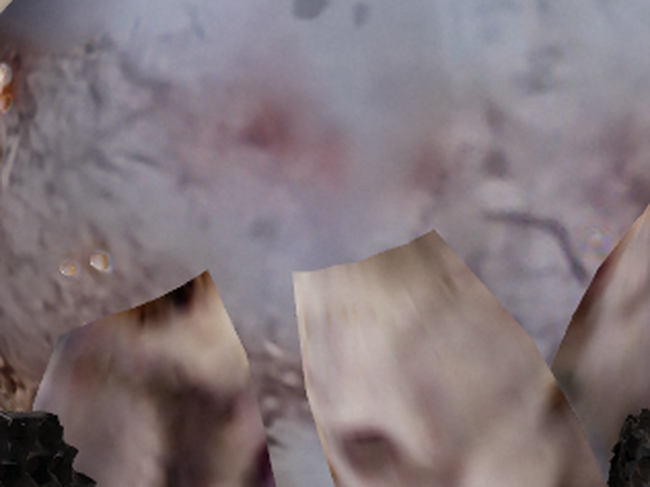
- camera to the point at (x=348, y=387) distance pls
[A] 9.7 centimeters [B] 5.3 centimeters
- [B] 5.3 centimeters
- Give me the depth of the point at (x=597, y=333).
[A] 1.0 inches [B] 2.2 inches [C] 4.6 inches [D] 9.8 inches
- [B] 2.2 inches
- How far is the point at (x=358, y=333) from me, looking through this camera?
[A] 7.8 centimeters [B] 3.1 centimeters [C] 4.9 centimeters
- [C] 4.9 centimeters
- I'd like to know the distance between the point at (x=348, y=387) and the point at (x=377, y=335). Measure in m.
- 0.008 meters.
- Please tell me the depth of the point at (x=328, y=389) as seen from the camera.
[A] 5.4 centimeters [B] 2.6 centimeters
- [A] 5.4 centimeters
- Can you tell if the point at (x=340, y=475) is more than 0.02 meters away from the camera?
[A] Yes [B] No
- [A] Yes
